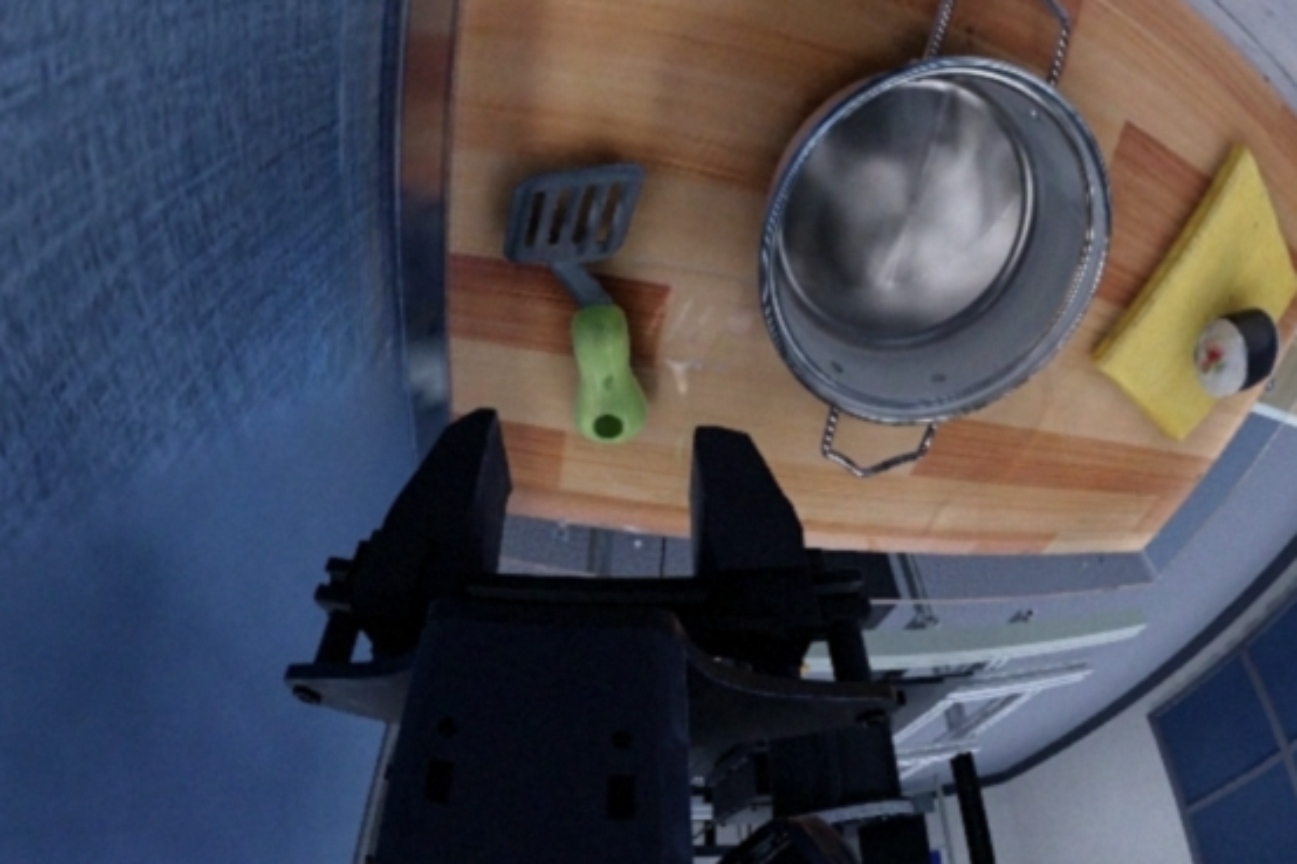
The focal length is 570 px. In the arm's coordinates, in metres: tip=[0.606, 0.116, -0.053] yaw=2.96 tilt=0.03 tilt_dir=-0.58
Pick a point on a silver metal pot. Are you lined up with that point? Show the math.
Silver metal pot: pixel (963, 174)
Going straight down, the gripper lands at: (607, 359)
Offset right in the image ≈ 0.098 m
Offset up in the image ≈ 0.055 m
Image right, in the arm's axes = (cos(yaw), sin(yaw)) = (cos(2.96), sin(2.96)) = (-0.984, 0.181)
Image up, in the arm's axes = (-sin(yaw), cos(yaw)) = (-0.181, -0.984)
Move = offset right × image right + offset up × image up = 0.098 × (-0.984, 0.181) + 0.055 × (-0.181, -0.984) = (-0.106, -0.036) m
Goal = tip + move = (0.606, 0.116) + (-0.106, -0.036) = (0.500, 0.080) m
Distance to move = √((-0.106)² + (-0.036)²) = 0.112 m
Lined up (within 0.02 m)? 0.112 ≥ 0.02, so no
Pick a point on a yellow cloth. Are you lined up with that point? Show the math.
Yellow cloth: pixel (1148, 336)
Going straight down, the gripper lands at: (607, 359)
Offset right in the image ≈ 0.196 m
Offset up in the image ≈ 0.011 m
Image right, in the arm's axes = (cos(yaw), sin(yaw)) = (cos(2.96), sin(2.96)) = (-0.984, 0.181)
Image up, in the arm's axes = (-sin(yaw), cos(yaw)) = (-0.181, -0.984)
Move = offset right × image right + offset up × image up = 0.196 × (-0.984, 0.181) + 0.011 × (-0.181, -0.984) = (-0.195, 0.025) m
Goal = tip + move = (0.606, 0.116) + (-0.195, 0.025) = (0.411, 0.141) m
Distance to move = √((-0.195)² + 0.025²) = 0.197 m
Lined up (within 0.02 m)? 0.197 ≥ 0.02, so no
